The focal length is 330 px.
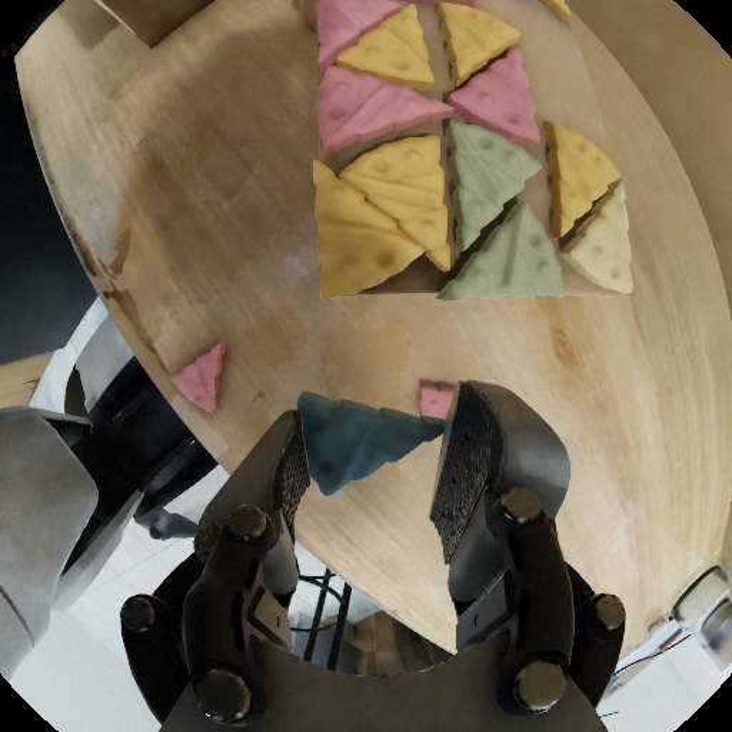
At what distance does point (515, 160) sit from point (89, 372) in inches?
35.93

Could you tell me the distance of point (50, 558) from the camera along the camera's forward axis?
0.529 ft

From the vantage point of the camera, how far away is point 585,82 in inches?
3.50

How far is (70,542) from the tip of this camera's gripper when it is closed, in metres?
0.348

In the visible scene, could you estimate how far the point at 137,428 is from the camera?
63.2 centimetres

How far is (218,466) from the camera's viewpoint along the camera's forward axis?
660 millimetres

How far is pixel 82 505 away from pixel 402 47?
448 millimetres

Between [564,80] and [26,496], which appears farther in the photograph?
[26,496]

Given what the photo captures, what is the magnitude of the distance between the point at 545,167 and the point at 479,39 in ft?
0.206

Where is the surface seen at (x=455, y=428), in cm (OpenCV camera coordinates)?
(2.3, 1.6, 8.2)

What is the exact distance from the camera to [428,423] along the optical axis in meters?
0.103

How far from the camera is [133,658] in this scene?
0.031 meters

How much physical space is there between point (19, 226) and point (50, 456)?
617 mm

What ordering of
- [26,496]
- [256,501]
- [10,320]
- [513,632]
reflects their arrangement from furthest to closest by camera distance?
[10,320] → [26,496] → [256,501] → [513,632]

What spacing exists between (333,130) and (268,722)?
5.77 inches

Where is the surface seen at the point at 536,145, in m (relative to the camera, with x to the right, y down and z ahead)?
(0.069, -0.089, 0.099)

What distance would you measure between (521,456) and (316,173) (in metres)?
0.102

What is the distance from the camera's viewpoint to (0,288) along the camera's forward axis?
0.449 metres

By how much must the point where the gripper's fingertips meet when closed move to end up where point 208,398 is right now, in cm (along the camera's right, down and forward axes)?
(-11.0, 0.5, 9.7)

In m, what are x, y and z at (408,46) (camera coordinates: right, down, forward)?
(0.016, -0.120, 0.082)

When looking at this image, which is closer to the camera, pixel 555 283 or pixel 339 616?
pixel 555 283

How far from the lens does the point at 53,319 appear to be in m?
0.766

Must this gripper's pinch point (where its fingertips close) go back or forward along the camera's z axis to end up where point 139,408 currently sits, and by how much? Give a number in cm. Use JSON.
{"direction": "forward", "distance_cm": 52.4}

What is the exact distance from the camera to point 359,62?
0.086 meters

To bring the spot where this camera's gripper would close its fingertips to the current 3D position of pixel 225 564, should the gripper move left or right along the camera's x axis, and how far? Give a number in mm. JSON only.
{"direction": "left", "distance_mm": 27}

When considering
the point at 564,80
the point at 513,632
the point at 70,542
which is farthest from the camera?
the point at 70,542

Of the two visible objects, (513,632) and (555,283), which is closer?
(513,632)
